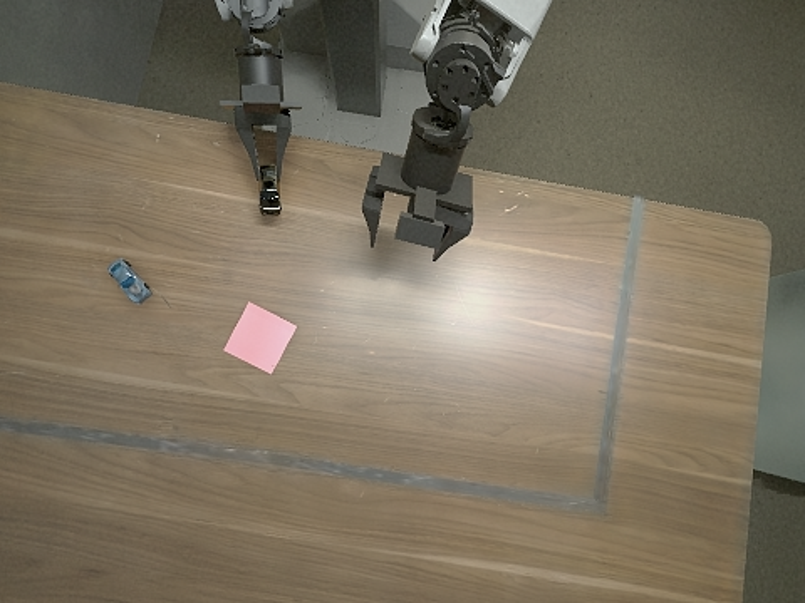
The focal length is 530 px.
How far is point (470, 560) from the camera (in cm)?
73.4
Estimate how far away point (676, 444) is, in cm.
77.0
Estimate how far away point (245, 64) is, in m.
0.676
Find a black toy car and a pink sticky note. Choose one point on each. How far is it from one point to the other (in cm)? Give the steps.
Black toy car: pixel (272, 195), depth ~ 73.6 cm
Pink sticky note: pixel (267, 330), depth ~ 75.8 cm
Difference across the image ~ 18.9 cm
Depth difference = 75.8 - 73.6 = 2.2 cm
Total distance = sqrt(difference across the image**2 + depth difference**2) = sqrt(18.9**2 + 2.2**2) = 19.0 cm
